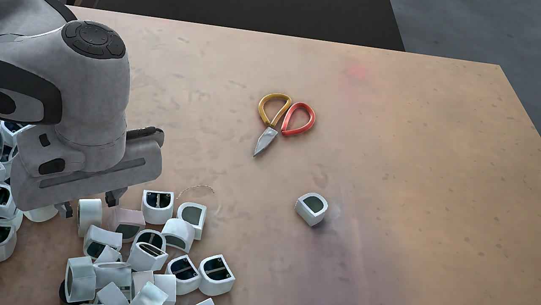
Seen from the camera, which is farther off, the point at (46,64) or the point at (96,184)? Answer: the point at (96,184)
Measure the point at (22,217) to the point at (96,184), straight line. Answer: 14.0 centimeters
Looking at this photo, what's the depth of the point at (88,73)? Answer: 67.7 centimeters
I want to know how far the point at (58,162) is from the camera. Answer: 74.8 centimeters
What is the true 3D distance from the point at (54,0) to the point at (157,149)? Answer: 23.3 centimeters
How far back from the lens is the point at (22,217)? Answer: 88.3 centimeters
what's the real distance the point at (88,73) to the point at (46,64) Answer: 4.8 centimeters
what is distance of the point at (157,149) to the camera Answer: 84.9 centimeters
